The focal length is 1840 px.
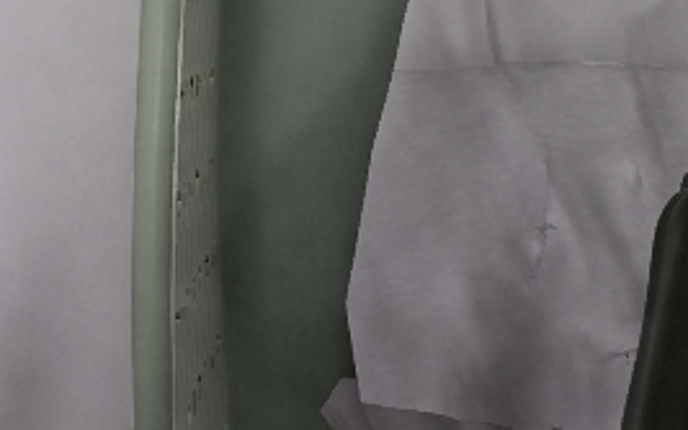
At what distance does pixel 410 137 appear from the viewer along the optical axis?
8.15 inches

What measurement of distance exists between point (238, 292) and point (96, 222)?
0.062ft

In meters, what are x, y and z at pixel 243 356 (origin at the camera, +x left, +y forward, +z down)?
(0.012, 0.221, 0.017)

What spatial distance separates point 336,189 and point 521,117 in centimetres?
2.9

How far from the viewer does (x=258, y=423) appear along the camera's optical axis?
0.732 feet

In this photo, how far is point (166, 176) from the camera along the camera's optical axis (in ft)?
0.380

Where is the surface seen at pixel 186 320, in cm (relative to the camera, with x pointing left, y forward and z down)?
(1.6, 18.6, 1.1)

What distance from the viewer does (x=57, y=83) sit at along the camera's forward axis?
0.218 m

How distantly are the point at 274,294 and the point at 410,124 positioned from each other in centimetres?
2.9

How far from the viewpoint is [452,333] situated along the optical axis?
0.186m

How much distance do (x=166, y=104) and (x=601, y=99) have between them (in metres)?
0.095

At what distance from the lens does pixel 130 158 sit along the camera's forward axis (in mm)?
220

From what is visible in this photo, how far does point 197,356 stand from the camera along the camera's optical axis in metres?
0.193

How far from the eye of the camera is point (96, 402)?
224mm

